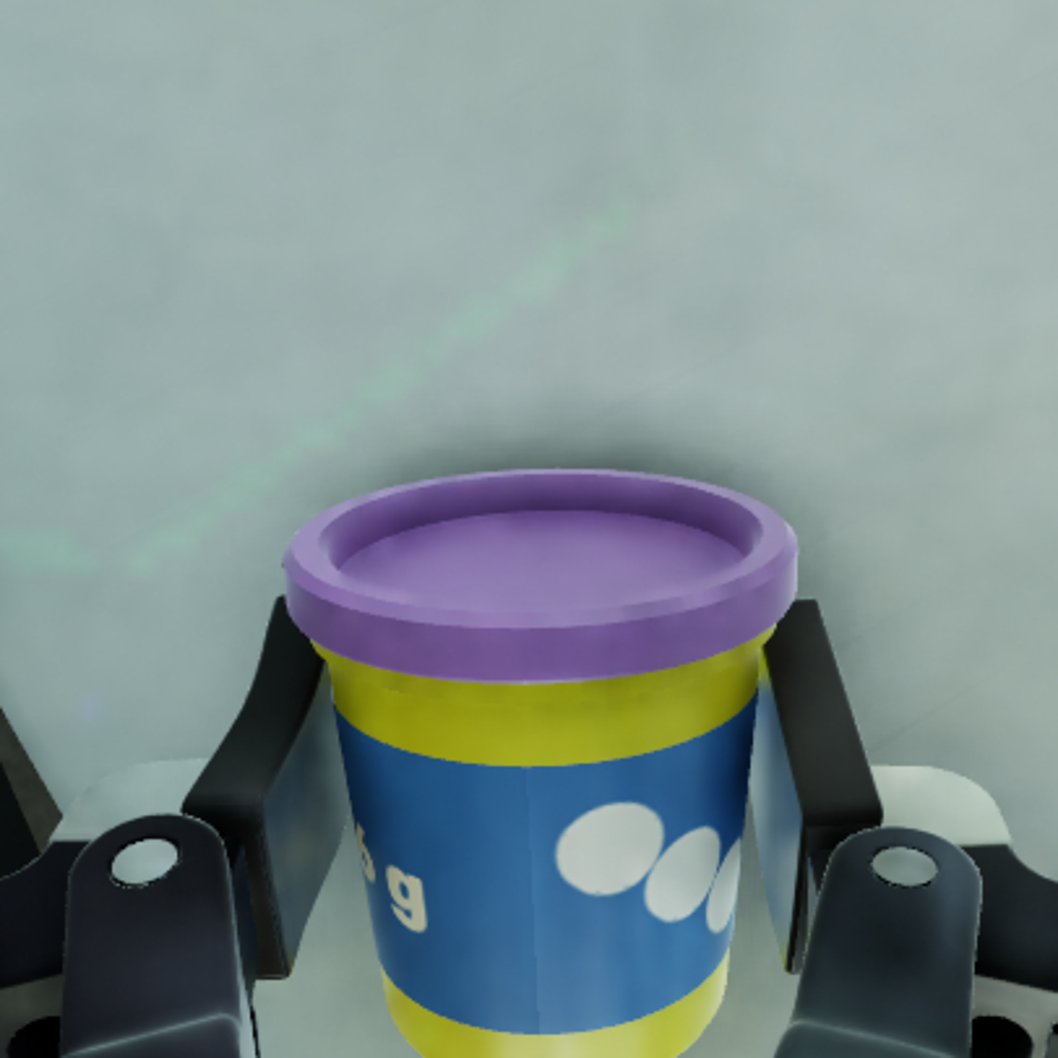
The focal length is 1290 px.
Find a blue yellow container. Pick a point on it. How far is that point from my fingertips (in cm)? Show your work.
Where the fingertips would meet: at (552, 665), depth: about 14.9 cm
Blue yellow container: at (501, 931), depth: about 12.0 cm
Ahead = object depth - fingertip depth = 12.0 - 14.9 = -2.9 cm
Right of the fingertips: about -0.4 cm
Down from the fingertips: about 2.3 cm
Straight-line distance = sqrt(ahead^2 + right^2 + down^2) = sqrt((-2.9)^2 + (-0.4)^2 + 2.3^2) = 3.7 cm
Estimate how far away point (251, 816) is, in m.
0.110
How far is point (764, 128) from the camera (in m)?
0.155
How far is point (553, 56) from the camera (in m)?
0.157
